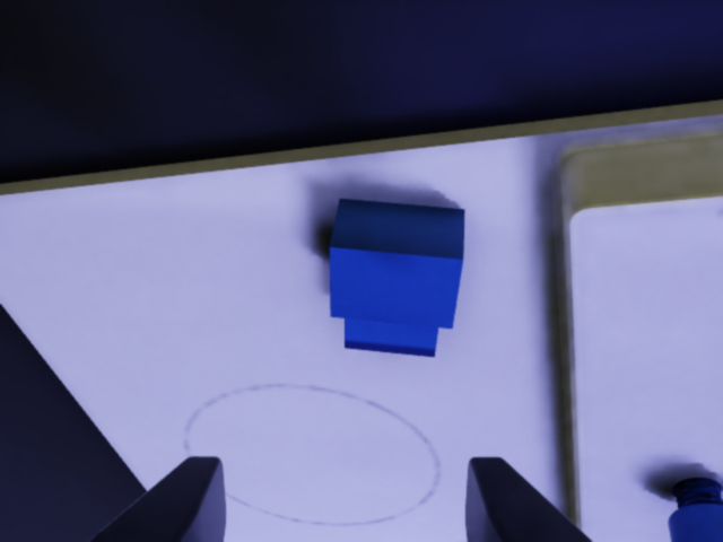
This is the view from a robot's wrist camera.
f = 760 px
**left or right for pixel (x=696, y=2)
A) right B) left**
A

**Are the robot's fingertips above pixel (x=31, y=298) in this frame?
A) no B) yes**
A

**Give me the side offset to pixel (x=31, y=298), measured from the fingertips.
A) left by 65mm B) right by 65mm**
A

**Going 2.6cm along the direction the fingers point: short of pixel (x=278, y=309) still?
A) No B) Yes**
B

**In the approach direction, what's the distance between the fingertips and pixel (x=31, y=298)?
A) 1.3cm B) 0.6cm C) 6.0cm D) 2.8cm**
C

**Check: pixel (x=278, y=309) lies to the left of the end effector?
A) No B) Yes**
B

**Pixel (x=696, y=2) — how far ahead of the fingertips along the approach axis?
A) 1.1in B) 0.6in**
A

